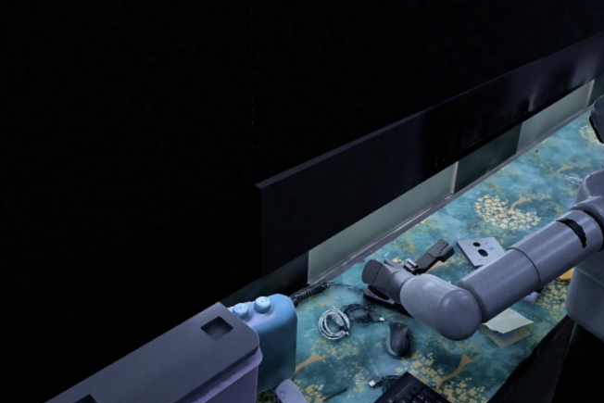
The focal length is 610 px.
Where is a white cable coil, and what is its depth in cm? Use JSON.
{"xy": [338, 321], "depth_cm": 156.8}
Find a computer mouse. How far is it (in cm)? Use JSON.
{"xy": [401, 349], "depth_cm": 148.8}
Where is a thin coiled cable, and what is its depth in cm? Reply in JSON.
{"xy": [368, 310], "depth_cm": 161.8}
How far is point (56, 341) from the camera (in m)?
0.655
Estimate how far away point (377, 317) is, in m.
1.601
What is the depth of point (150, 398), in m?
0.882
